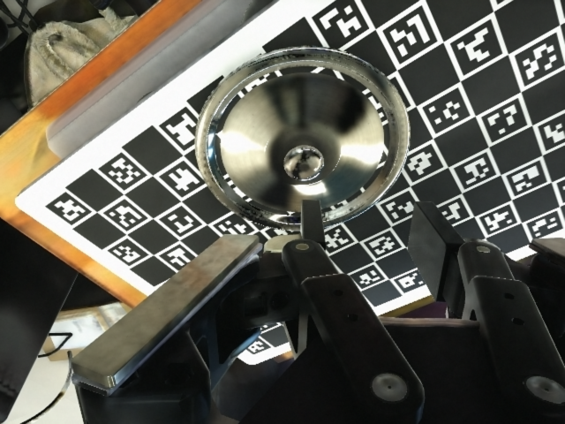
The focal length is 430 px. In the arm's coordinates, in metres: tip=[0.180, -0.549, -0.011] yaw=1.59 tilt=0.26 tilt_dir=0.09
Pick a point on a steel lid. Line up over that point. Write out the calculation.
Steel lid: pixel (335, 127)
Going straight down, the gripper lands at: (350, 160)
Gap right in the picture ≈ -0.009 m
Gap up in the picture ≈ 0.018 m
Picture right, in the arm's axes = (cos(yaw), sin(yaw)) = (cos(1.59), sin(1.59)) = (-0.019, 1.000)
Picture up, in the arm's axes = (-sin(yaw), cos(yaw)) = (-1.000, -0.019)
Move = gap right × picture right + gap up × picture up = -0.009 × (-0.019, 1.000) + 0.018 × (-1.000, -0.019) = (-0.018, -0.009) m
New position = tip + move = (0.180, -0.549) + (-0.018, -0.009) = (0.162, -0.558) m
Length of the move = √((-0.018)² + (-0.009)²) = 0.02012 m
Already lined up (within 0.02 m)? 0.02012 ≥ 0.02, so no
